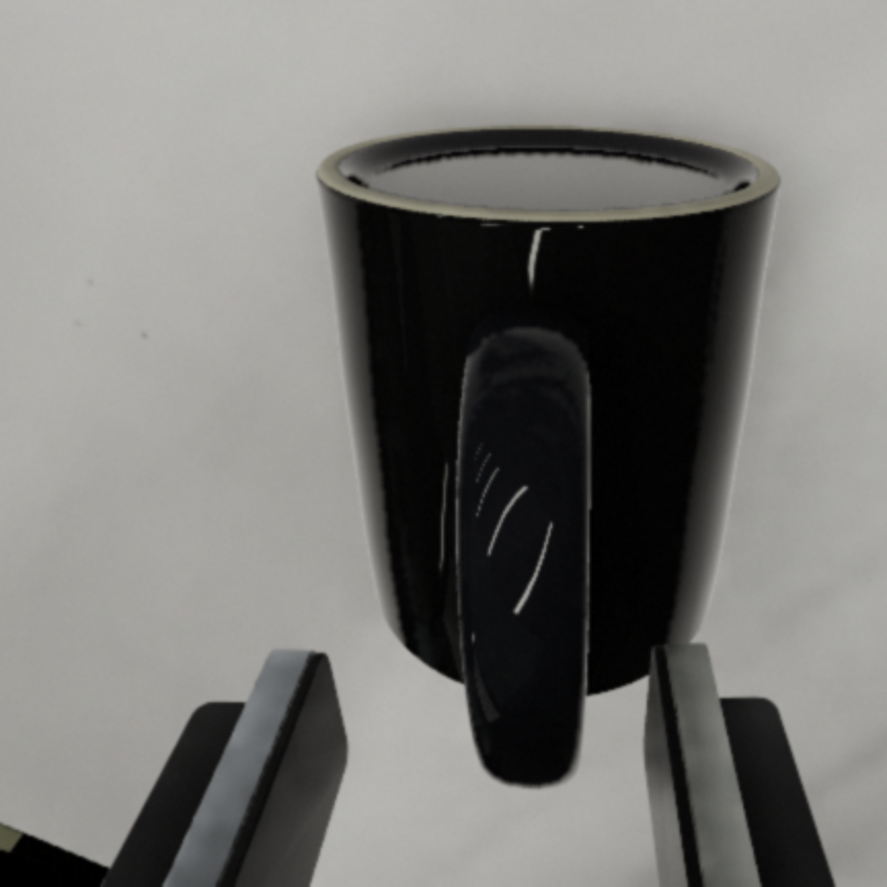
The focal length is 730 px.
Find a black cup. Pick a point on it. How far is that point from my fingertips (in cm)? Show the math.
Where the fingertips would meet: at (493, 684), depth: about 9.3 cm
Black cup: at (606, 333), depth: about 10.7 cm
Ahead = object depth - fingertip depth = 10.7 - 9.3 = 1.4 cm
Right of the fingertips: about 1.5 cm
Down from the fingertips: about -4.7 cm
Total distance = sqrt(ahead^2 + right^2 + down^2) = sqrt(1.4^2 + 1.5^2 + (-4.7)^2) = 5.1 cm
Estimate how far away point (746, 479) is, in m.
0.212
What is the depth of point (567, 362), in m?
0.085
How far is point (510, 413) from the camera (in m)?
0.080
